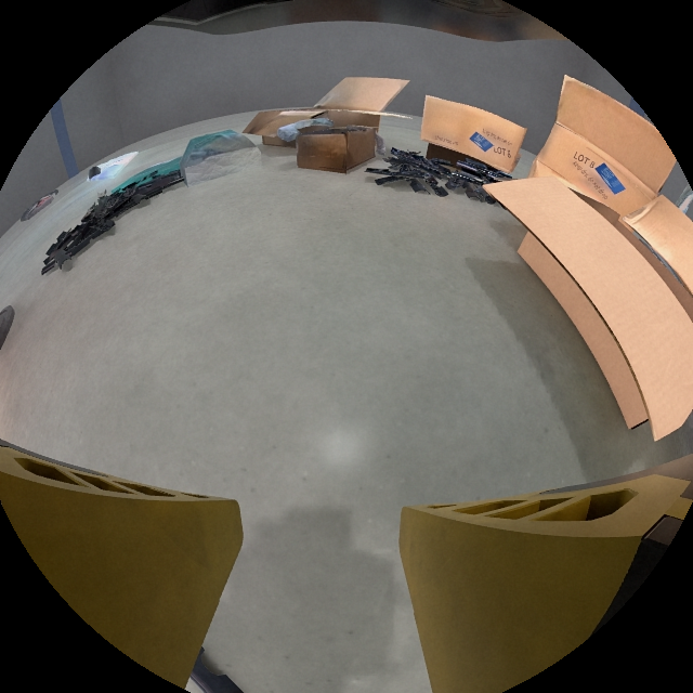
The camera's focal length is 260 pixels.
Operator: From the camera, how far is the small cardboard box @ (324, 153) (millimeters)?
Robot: 469
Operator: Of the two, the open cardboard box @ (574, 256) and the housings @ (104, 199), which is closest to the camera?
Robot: open cardboard box
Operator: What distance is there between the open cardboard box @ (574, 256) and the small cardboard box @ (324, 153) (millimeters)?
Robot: 528
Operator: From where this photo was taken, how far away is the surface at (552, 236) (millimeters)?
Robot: 179
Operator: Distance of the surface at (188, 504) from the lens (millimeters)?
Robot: 37
